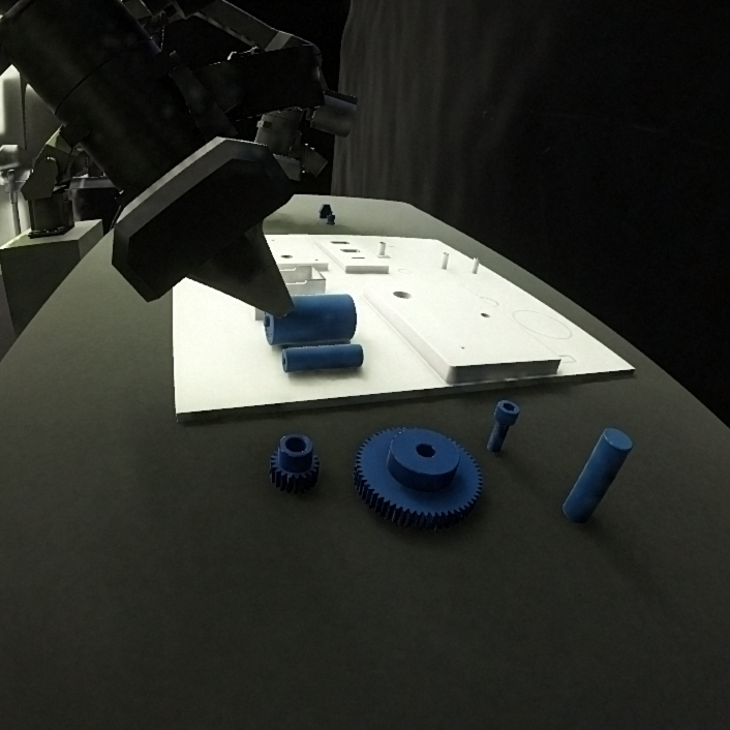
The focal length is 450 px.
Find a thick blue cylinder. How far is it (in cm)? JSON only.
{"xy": [338, 326], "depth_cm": 29.8}
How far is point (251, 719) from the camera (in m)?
0.12
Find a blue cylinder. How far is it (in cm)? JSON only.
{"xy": [590, 478], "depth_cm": 18.0}
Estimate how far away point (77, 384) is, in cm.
26.1
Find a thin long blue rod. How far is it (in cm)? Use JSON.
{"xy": [310, 358], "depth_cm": 27.1}
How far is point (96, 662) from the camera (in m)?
0.12
